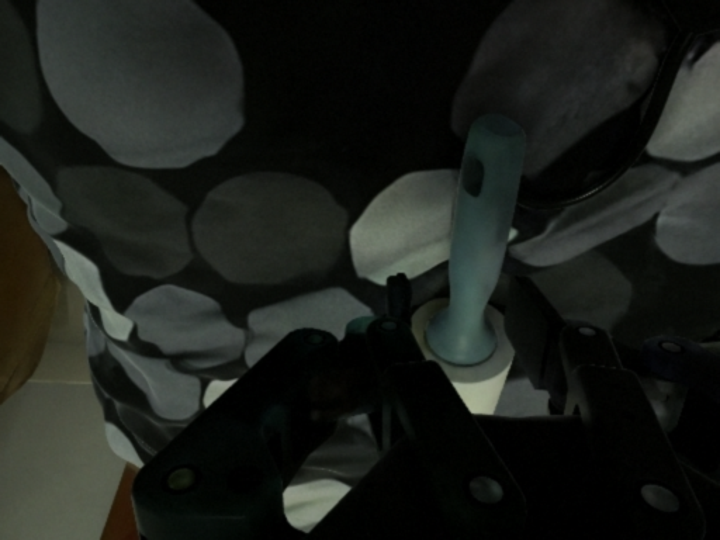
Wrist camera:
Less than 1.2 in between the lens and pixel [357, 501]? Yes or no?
no
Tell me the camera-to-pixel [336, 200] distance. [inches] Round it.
9 in
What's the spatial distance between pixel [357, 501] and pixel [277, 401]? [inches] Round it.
1 in
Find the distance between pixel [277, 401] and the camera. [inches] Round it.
4 in
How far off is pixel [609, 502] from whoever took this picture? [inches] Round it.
3 in
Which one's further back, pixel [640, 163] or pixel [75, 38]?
pixel [640, 163]
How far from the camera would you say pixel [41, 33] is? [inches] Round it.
7 in
